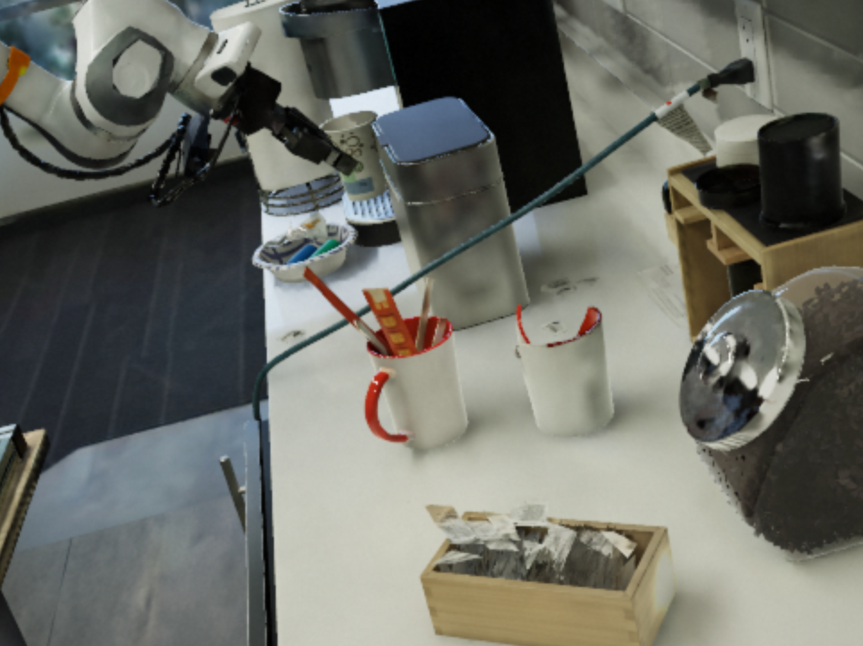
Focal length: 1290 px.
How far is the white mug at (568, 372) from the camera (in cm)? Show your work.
True size ~ 8.2 cm
Edge pixels: (524, 379), (608, 367)
Size in the image = sqrt((608 - 524)**2 + (379 - 367)**2) = 85 px
Distance from the camera = focal length * true size / size in the image = 1290 * 8.2 / 85 = 124.4 cm
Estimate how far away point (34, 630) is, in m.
2.769
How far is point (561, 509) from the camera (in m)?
1.168
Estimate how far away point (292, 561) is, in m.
1.194
